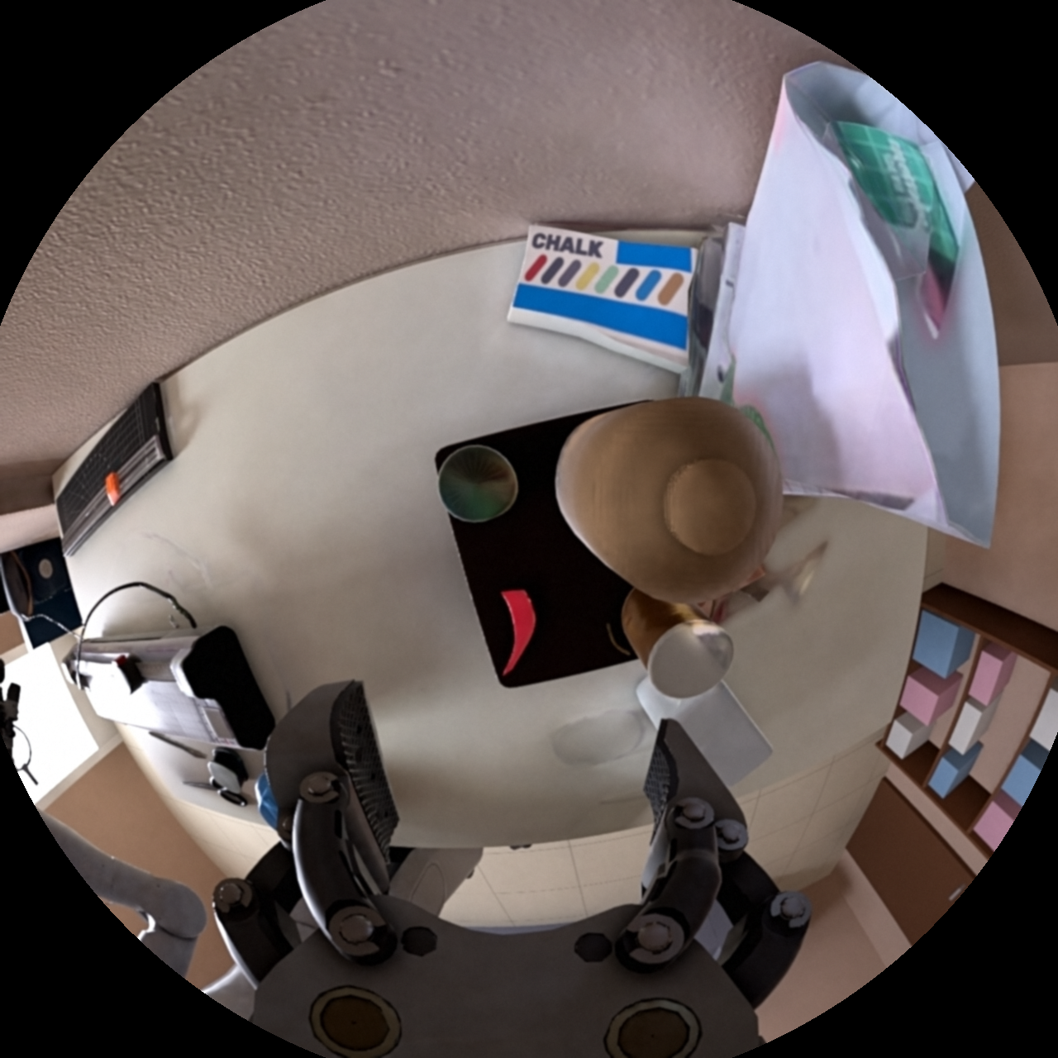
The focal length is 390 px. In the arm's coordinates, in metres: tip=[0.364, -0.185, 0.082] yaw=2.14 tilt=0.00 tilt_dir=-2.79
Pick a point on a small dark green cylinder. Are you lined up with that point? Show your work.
Small dark green cylinder: pixel (483, 478)
Going straight down, the gripper lands at: (521, 612)
Gap right in the image ≈ -0.015 m
Gap up in the image ≈ 0.076 m
Image right, in the arm's axes = (cos(yaw), sin(yaw)) = (cos(2.14), sin(2.14)) = (-0.539, 0.842)
Image up, in the arm's axes = (-sin(yaw), cos(yaw)) = (-0.842, -0.539)
Move = gap right × image right + gap up × image up = -0.015 × (-0.539, 0.842) + 0.076 × (-0.842, -0.539) = (-0.056, -0.054) m
Target = tip + move = (0.364, -0.185) + (-0.056, -0.054) = (0.308, -0.239) m
Distance to move = √((-0.056)² + (-0.054)²) = 0.078 m
Lined up (within 0.02 m)? 0.078 ≥ 0.02, so no
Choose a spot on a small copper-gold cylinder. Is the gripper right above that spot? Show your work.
Small copper-gold cylinder: pixel (672, 648)
Going straight down, the gripper lands at: (521, 612)
Gap right in the image ≈ 0.069 m
Gap up in the image ≈ 0.002 m
Image right, in the arm's axes = (cos(yaw), sin(yaw)) = (cos(2.14), sin(2.14)) = (-0.539, 0.842)
Image up, in the arm's axes = (-sin(yaw), cos(yaw)) = (-0.842, -0.539)
Move = gap right × image right + gap up × image up = 0.069 × (-0.539, 0.842) + 0.002 × (-0.842, -0.539) = (-0.039, 0.057) m
Target = tip + move = (0.364, -0.185) + (-0.039, 0.057) = (0.325, -0.128) m
Distance to move = √((-0.039)² + 0.057²) = 0.069 m
Lined up (within 0.02 m)? 0.069 ≥ 0.02, so no
